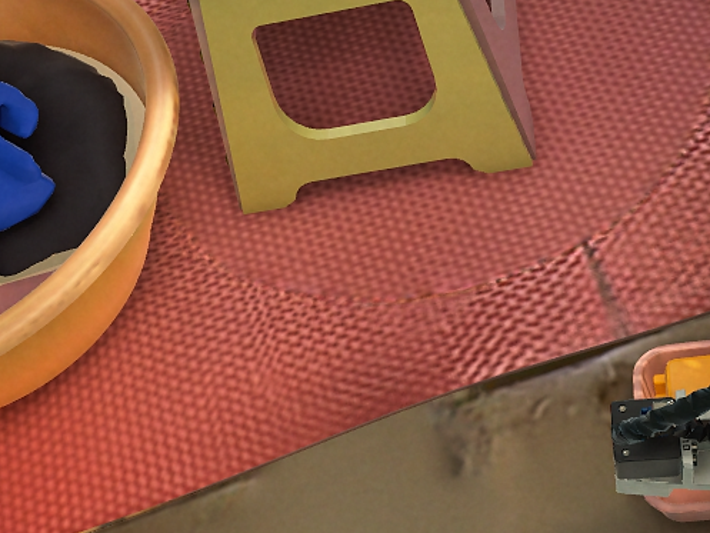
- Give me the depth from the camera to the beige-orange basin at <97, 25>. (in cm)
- 112.8 cm
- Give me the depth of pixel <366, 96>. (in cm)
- 115.9 cm
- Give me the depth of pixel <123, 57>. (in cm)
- 112.0 cm
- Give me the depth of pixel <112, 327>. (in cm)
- 108.9 cm
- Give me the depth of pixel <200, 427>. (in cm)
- 102.1 cm
